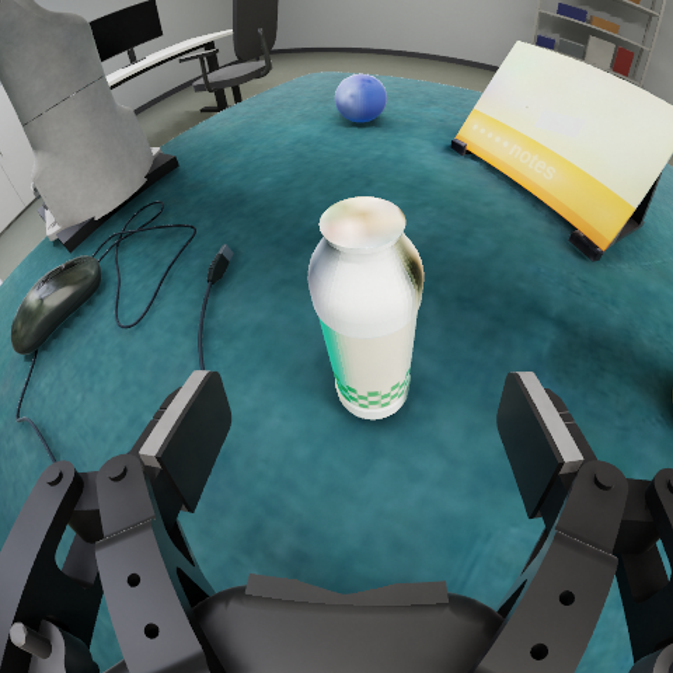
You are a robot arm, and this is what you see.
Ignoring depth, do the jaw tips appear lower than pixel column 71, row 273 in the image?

Yep.

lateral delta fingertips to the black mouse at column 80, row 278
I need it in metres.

With respect to the gripper tips, the lateral displacement of the black mouse at column 80, row 278 is 0.245 metres left.

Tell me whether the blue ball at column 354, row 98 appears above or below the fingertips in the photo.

In the photo, the blue ball at column 354, row 98 is above the fingertips.

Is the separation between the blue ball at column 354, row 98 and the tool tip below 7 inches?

Nope

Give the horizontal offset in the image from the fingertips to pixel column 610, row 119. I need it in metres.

In the left-right direction, pixel column 610, row 119 is displaced from the claw by 0.207 metres right.

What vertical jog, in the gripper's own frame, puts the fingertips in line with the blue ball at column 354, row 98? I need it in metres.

The TCP, moving up or down in gripper coordinates to center on the blue ball at column 354, row 98, needs to go 0.144 metres up.

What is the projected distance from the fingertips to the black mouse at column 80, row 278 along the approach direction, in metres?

Measured along the approach axis, the fingertips are short of the black mouse at column 80, row 278 by 0.126 metres.

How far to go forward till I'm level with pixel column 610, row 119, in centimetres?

Pixel column 610, row 119 lies ahead of the gripper tips, along the gripper axis, by 19.3 centimetres.

